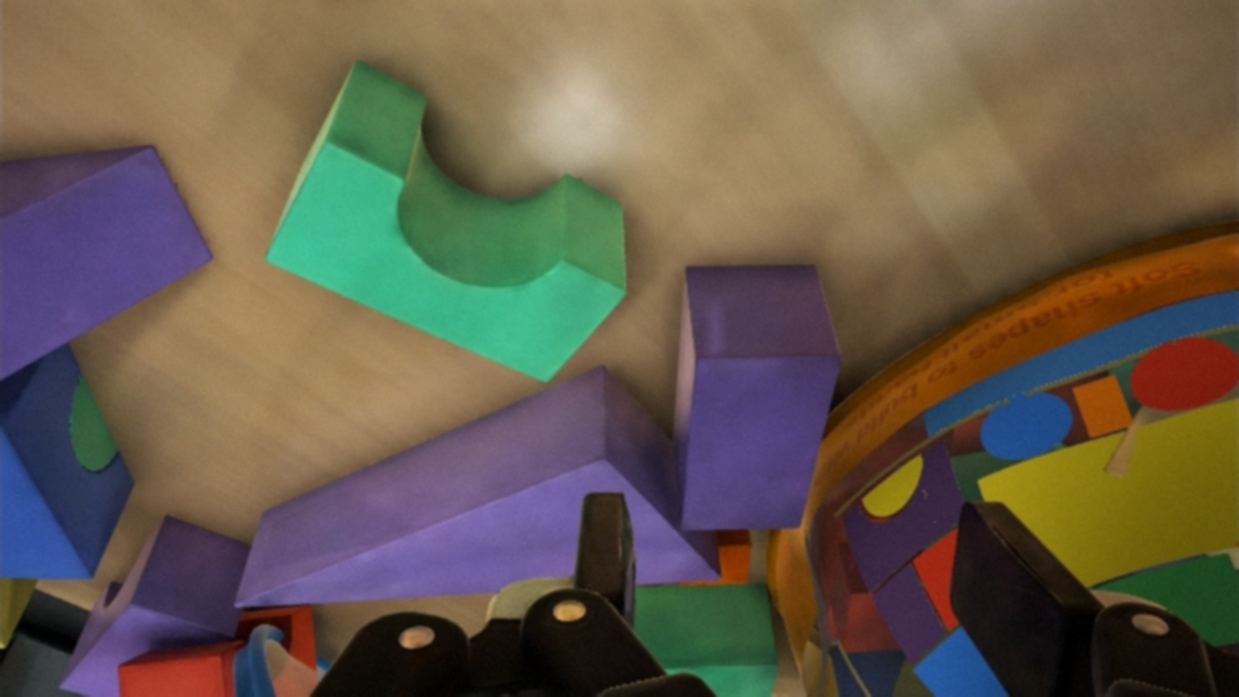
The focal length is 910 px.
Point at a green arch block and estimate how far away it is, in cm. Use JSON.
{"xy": [368, 241], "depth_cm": 20.2}
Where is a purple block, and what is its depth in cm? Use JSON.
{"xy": [760, 450], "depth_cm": 25.6}
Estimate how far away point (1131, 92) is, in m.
0.222
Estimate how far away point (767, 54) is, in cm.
21.3
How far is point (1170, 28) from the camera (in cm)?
21.1
